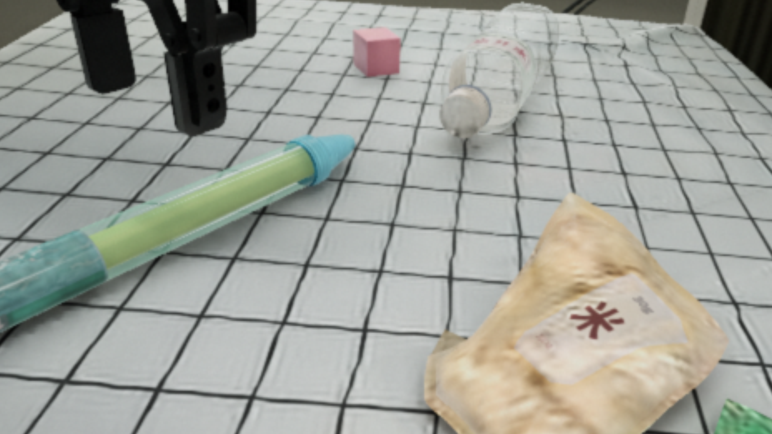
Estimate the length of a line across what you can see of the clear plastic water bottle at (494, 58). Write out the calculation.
Real size ≈ 6.2 cm
Edges: (471, 43), (534, 84)
Size in pixels = √((534 − 471)² + (84 − 43)²) = 75 px
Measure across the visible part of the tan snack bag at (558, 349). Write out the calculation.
Real size ≈ 8.2 cm
Edges: (504, 293), (640, 433)
Size in pixels = √((640 − 504)² + (433 − 293)²) = 195 px
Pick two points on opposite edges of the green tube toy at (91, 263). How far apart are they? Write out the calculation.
Real size ≈ 2.8 cm
Edges: (76, 229), (101, 284)
Size in pixels = √((101 − 76)² + (284 − 229)²) = 60 px
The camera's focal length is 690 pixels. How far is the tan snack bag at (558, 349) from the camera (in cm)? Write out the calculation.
Distance = focal length × real size / size in pixels = 690 × 8.2 / 195 = 29.0 cm
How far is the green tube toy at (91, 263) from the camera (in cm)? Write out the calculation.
Distance = focal length × real size / size in pixels = 690 × 2.8 / 60 = 32.2 cm
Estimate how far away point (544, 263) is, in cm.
31.1
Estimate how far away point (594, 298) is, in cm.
29.6
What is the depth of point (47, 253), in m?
0.306
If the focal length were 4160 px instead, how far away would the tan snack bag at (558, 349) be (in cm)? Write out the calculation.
Distance = focal length × real size / size in pixels = 4160 × 8.2 / 195 = 174.9 cm
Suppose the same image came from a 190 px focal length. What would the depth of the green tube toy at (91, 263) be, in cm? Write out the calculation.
Distance = focal length × real size / size in pixels = 190 × 2.8 / 60 = 8.9 cm
